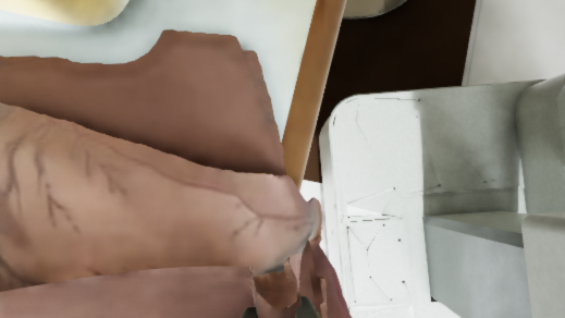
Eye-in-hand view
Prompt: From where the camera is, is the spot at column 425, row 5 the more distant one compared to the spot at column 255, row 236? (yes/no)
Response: Yes.

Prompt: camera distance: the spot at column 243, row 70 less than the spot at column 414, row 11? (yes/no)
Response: Yes.

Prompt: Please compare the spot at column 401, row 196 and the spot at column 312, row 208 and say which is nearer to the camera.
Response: The spot at column 312, row 208.

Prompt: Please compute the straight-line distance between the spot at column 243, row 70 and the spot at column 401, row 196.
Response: 54.5 centimeters.

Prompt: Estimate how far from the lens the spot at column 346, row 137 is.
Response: 68.1 centimeters.

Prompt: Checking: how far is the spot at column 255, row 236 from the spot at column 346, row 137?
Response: 53.6 centimeters.

